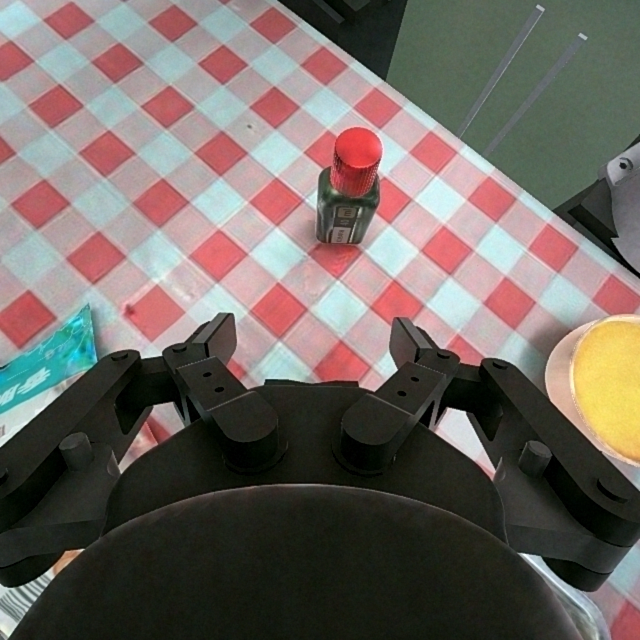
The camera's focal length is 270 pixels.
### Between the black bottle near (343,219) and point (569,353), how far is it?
That's roughly 210 millimetres.

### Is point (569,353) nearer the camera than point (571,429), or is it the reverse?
That would be point (571,429).

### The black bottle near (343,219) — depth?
Roughly 223 millimetres.

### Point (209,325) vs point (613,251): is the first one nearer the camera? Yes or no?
Yes.

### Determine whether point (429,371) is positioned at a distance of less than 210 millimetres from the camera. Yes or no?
Yes.

